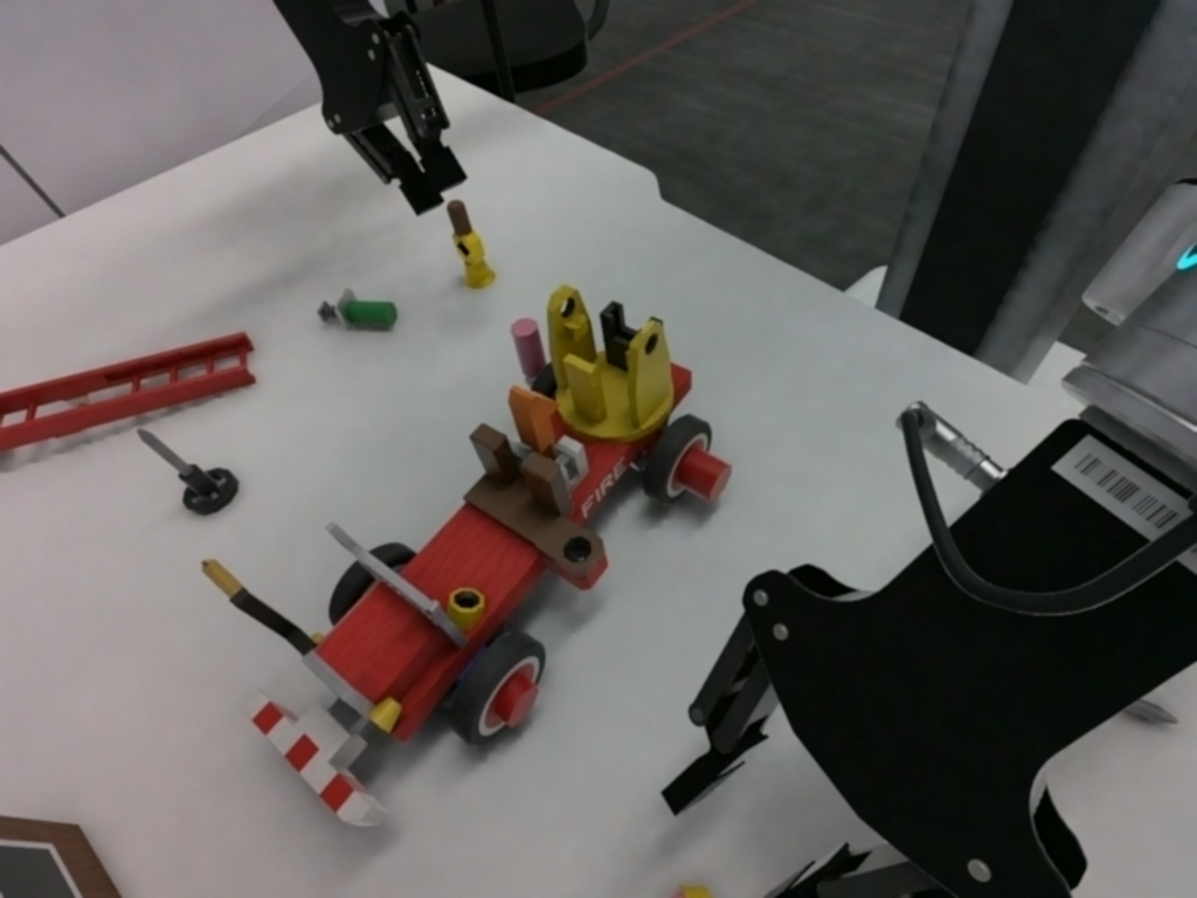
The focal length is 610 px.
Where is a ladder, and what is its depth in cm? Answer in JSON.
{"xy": [80, 394], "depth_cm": 41.6}
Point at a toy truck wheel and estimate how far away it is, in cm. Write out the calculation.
Location: (498, 688)
Opposite edges: (468, 665), (528, 712)
Span in the image = √((528 - 468)² + (712 - 665)²) = 76 px
True span ≈ 3.2 cm
Distance from the camera = focal length × true span / span in the image = 610 × 3.2 / 76 = 25.7 cm
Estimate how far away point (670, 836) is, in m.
0.24
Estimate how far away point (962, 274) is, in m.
0.62
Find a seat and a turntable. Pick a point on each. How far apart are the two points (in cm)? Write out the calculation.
Seat: at (516, 504), depth ≈ 27.7 cm
Turntable: at (634, 364), depth ≈ 26.3 cm
Gap in the image plane ≈ 8.1 cm
Depth gap = 27.7 - 26.3 = 1.4 cm
Distance = √(gap in the image plane² + depth gap²) = √(8.1² + 1.4²) = 8.2 cm
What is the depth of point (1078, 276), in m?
0.57
